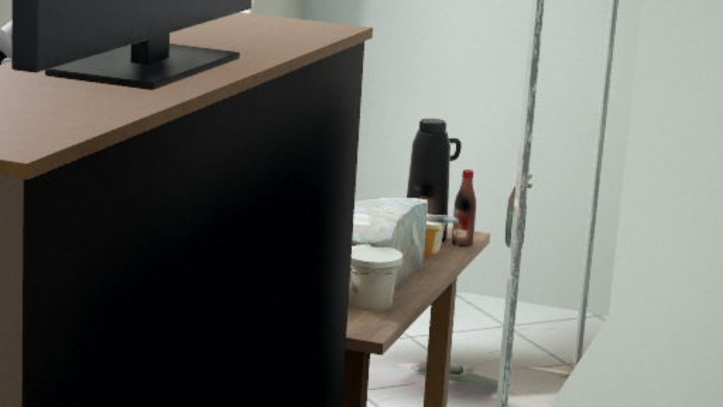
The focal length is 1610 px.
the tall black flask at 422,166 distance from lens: 3.89m.
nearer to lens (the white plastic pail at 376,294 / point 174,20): Point 174,20.
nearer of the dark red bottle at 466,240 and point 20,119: Point 20,119.
